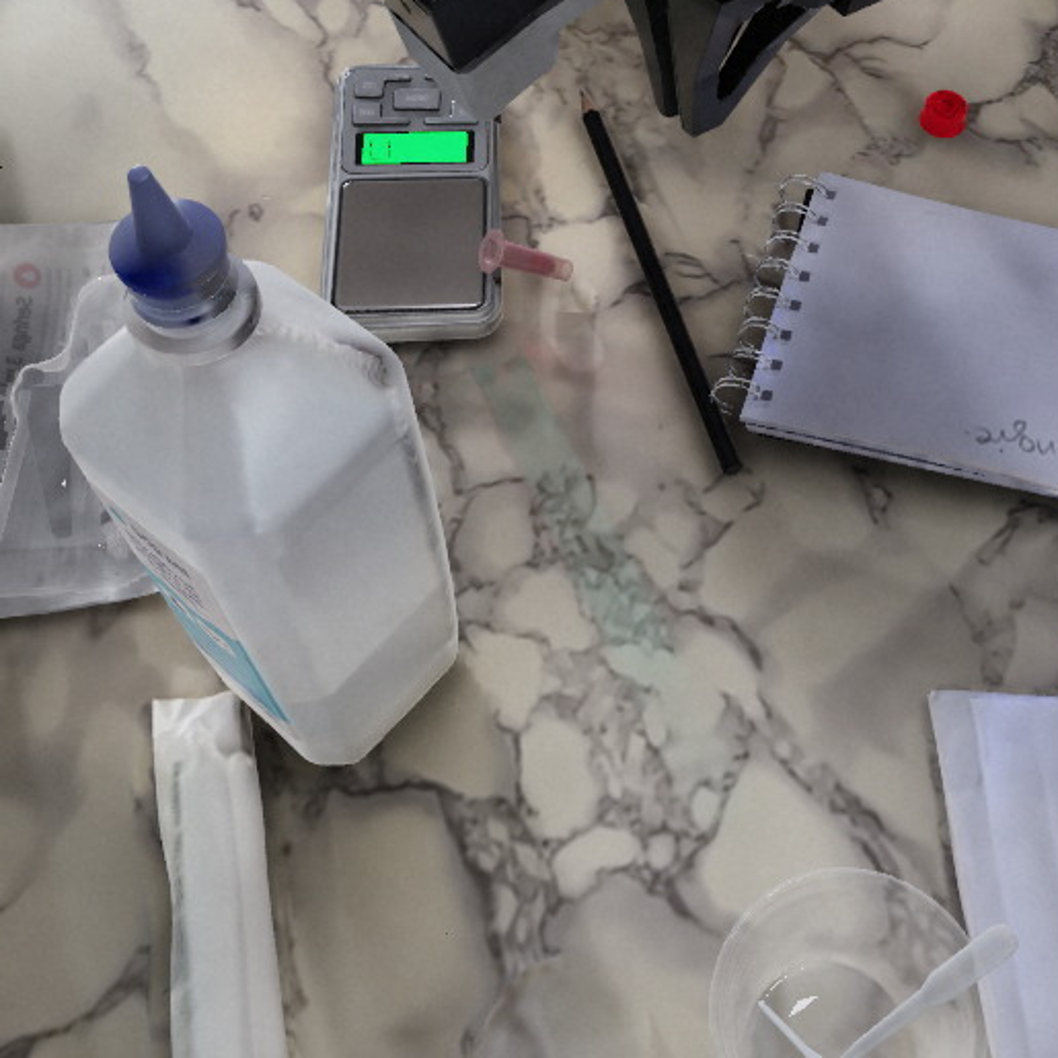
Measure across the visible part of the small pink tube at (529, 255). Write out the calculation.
Real size: about 3.3 cm
Endpoints: (479, 250), (568, 259)
Size in pixels = sqrt((568 - 479)^2 + (259 - 250)^2) = 89 px
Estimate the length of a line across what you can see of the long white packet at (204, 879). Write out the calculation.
Real size: about 2.6 cm
Endpoints: (170, 883), (266, 873)
Size in pixels = sqrt((266 - 170)^2 + (883 - 873)^2) = 97 px
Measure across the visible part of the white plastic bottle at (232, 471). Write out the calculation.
Real size: about 7.7 cm
Endpoints: (127, 542), (400, 360)
Size in pixels = sqrt((400 - 127)^2 + (542 - 360)^2) = 328 px
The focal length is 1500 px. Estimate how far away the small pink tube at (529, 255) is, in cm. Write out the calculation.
Distance from the camera = focal length * real size / size in pixels = 1500 * 3.3 / 89 = 55.6 cm
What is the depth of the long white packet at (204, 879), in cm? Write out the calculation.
Distance from the camera = focal length * real size / size in pixels = 1500 * 2.6 / 97 = 40.2 cm
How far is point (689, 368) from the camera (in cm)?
51.1
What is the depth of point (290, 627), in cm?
35.3
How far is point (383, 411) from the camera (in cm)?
32.4
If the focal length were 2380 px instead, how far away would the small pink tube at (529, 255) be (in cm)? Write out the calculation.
Distance from the camera = focal length * real size / size in pixels = 2380 * 3.3 / 89 = 88.2 cm
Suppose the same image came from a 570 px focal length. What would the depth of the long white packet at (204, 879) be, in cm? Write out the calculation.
Distance from the camera = focal length * real size / size in pixels = 570 * 2.6 / 97 = 15.3 cm
